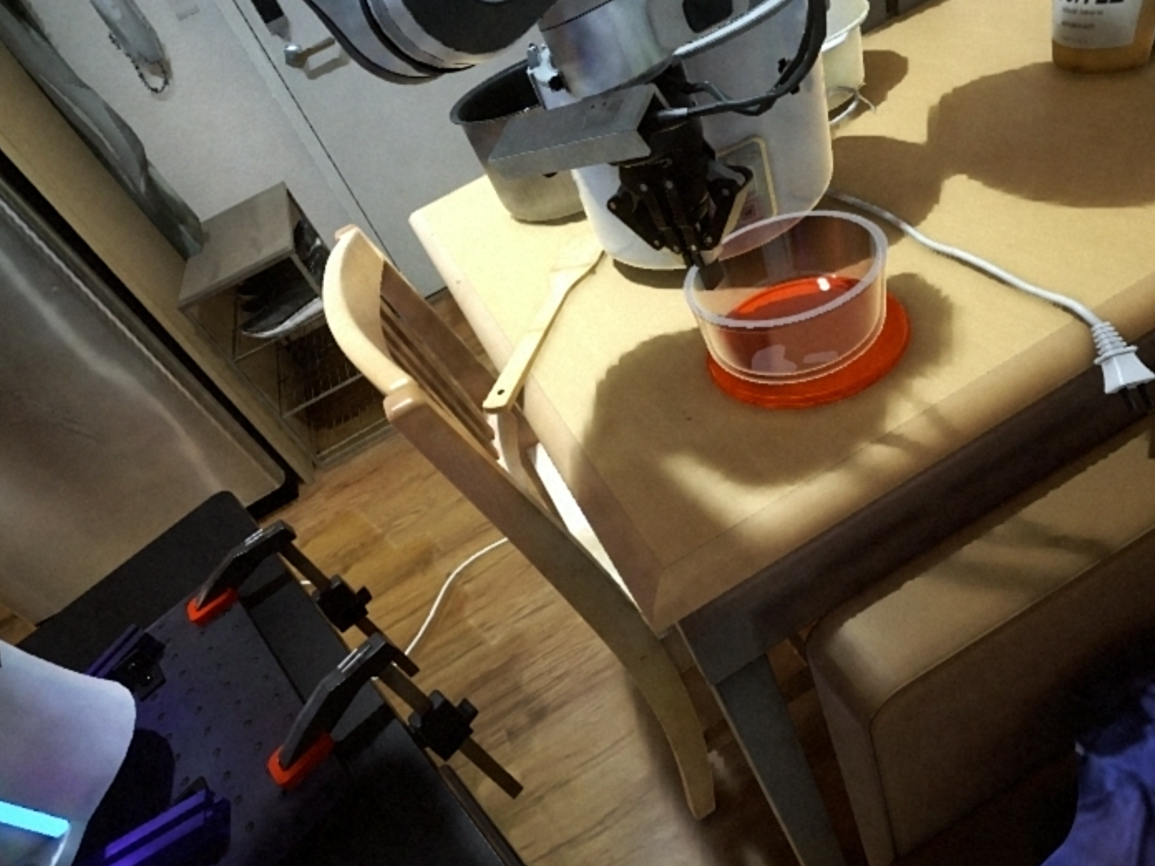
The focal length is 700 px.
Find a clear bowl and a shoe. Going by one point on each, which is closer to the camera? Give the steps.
Clear bowl: pixel (792, 307), depth ≈ 58.8 cm
Shoe: pixel (284, 307), depth ≈ 187.5 cm
Depths: 58.8 < 187.5
Closer to the camera: clear bowl
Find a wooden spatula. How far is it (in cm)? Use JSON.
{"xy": [576, 266], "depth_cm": 79.0}
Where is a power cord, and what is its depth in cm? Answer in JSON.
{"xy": [1125, 364], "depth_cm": 46.0}
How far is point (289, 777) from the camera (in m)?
0.461
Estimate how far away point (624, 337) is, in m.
0.666
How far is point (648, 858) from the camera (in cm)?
105.7
